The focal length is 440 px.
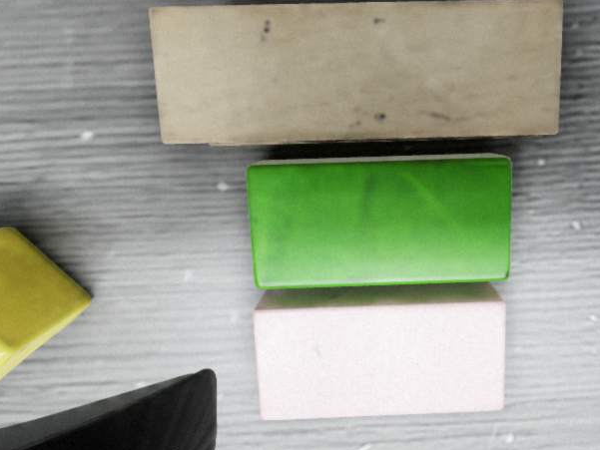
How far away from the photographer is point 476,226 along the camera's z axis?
0.318 ft

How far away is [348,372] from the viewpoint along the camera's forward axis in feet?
0.358

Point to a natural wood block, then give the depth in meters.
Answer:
(515,67), 0.075 meters

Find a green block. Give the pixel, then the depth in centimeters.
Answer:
[444,202], 9.7 centimeters

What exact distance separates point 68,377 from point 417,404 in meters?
0.096

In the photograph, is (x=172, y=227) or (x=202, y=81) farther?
(x=172, y=227)

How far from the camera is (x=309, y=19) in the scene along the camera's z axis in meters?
0.079

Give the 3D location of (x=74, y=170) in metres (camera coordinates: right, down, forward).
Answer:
(-0.056, -0.015, 0.125)

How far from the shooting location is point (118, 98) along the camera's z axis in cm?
11.8

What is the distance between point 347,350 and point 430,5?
0.078 m

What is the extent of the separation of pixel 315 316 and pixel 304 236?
1.9cm

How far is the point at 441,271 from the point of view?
0.330 feet

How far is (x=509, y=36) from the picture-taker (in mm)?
74

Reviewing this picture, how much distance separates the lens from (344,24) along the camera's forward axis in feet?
0.255

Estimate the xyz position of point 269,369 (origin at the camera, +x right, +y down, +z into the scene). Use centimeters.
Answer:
(-0.6, 3.4, 11.2)

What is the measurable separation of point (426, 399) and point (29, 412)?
110 millimetres

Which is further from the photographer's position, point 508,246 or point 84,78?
point 84,78

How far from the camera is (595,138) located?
0.333 ft

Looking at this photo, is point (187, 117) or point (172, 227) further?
point (172, 227)
